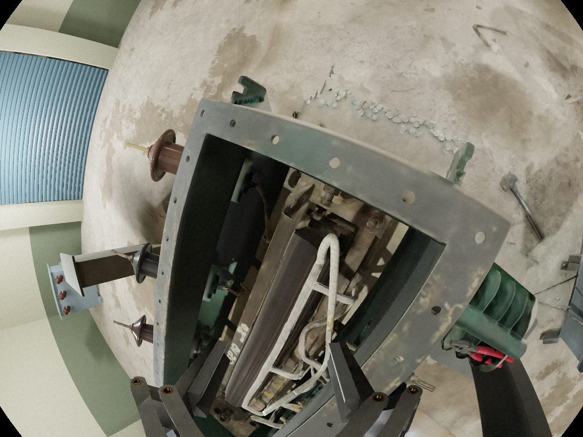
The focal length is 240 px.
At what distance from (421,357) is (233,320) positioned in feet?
1.72

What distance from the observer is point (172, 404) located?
2.92 inches

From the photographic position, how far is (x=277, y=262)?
433 mm

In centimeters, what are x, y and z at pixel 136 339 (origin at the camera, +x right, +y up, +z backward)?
(-47.5, -37.2, -56.2)

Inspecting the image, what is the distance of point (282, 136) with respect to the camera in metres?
0.22

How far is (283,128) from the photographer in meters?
0.22

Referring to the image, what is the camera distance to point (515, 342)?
10.56 inches

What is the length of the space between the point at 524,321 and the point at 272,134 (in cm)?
57.7

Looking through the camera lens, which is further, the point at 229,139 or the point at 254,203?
the point at 254,203

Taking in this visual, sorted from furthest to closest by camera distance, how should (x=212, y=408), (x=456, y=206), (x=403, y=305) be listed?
(x=212, y=408) > (x=403, y=305) > (x=456, y=206)

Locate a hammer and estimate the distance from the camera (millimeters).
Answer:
(511, 180), 667 millimeters

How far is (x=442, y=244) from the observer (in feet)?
0.53

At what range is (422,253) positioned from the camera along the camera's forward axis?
0.807ft

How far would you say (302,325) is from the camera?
1.371ft

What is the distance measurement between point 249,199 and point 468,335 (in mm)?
621

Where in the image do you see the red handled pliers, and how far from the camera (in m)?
(459, 346), 0.323 m

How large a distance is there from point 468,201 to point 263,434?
0.81 metres

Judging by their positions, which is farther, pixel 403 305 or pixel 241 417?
pixel 241 417

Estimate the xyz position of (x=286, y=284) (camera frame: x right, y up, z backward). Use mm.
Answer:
(-8, -109, -386)

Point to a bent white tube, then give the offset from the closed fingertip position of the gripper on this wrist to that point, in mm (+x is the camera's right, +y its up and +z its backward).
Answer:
[333, 272], offset (64, 29, -130)
